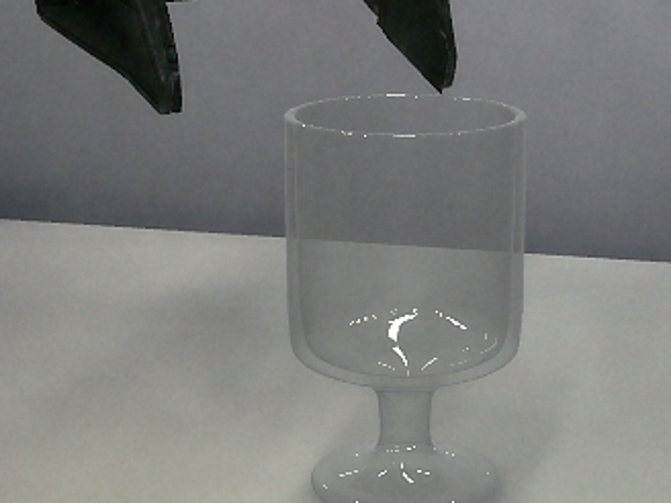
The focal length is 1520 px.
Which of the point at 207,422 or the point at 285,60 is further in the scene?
the point at 285,60

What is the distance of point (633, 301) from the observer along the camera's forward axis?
64.0 centimetres

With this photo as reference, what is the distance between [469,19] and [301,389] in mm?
289

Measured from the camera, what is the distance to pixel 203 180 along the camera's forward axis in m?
0.83

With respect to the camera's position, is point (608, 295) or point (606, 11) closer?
point (608, 295)

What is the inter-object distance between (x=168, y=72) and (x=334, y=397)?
0.13 m

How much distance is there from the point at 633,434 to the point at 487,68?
313 mm

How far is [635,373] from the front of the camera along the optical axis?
0.55 meters

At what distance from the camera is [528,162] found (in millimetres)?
771

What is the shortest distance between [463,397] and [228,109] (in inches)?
12.91

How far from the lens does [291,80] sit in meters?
0.80

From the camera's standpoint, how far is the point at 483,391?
1.758ft

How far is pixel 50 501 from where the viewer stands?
451mm

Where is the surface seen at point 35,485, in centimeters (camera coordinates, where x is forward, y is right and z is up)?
(46.3, -9.1, -7.1)

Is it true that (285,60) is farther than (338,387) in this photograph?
Yes

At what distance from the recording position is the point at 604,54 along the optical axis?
74.7cm

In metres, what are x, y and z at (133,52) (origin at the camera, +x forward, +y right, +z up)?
(0.496, -0.065, 0.065)

